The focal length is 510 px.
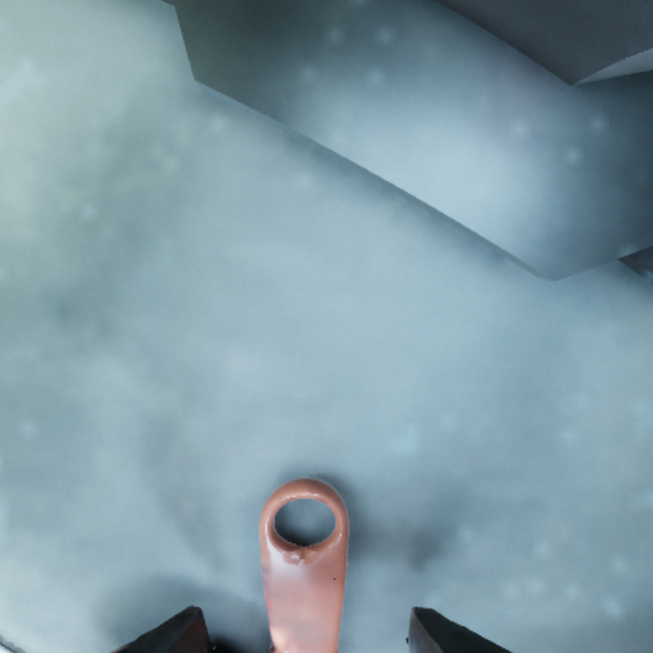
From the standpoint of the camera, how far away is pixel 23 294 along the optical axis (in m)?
0.121

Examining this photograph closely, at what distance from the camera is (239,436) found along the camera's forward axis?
0.131 m

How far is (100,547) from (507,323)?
134mm

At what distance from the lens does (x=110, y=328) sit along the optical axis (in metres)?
0.124

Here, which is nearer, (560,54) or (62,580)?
(560,54)

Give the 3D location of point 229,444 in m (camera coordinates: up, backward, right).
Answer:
(-0.031, -0.131, -0.025)

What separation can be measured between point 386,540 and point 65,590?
0.106 meters

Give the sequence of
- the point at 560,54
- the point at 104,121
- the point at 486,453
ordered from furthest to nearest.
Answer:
the point at 486,453, the point at 104,121, the point at 560,54

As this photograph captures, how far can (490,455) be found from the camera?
0.442 ft

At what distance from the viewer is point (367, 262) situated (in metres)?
0.123

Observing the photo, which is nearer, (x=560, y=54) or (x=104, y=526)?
(x=560, y=54)

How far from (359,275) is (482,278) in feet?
0.102

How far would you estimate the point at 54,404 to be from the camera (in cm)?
12.8

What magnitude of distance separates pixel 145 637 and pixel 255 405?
0.215 ft

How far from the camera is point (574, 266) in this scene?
0.100 meters

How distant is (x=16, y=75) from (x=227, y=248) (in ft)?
0.254

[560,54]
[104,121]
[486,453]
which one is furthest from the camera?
[486,453]

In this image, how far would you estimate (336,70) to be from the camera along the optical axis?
0.091 m

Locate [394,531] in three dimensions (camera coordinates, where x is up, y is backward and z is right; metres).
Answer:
(-0.059, -0.139, 0.020)

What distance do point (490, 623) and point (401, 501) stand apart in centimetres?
6.4

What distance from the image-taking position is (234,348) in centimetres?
12.6

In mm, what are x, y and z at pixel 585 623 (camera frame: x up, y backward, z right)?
(-112, -152, 95)

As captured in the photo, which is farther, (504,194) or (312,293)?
(312,293)
